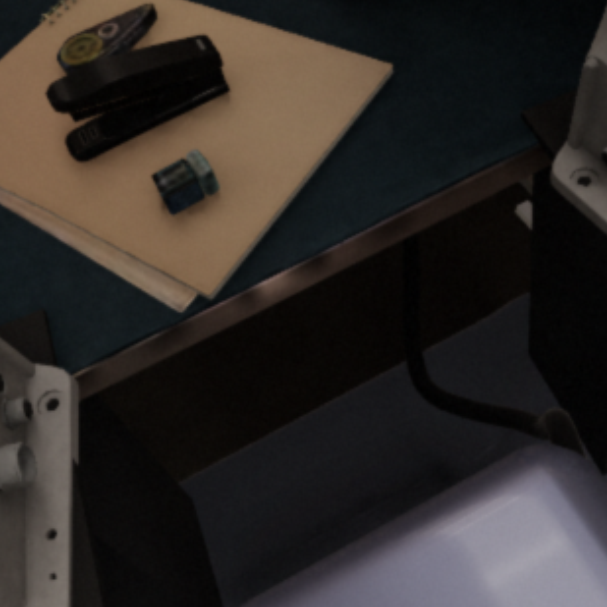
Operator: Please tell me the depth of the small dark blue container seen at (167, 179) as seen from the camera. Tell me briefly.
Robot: Roughly 54.5 cm.
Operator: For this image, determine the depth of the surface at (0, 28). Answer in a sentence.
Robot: That's 71.9 cm.
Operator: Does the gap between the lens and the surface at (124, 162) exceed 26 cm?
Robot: yes
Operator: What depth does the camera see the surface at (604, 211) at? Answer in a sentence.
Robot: It's roughly 48.6 cm from the lens.
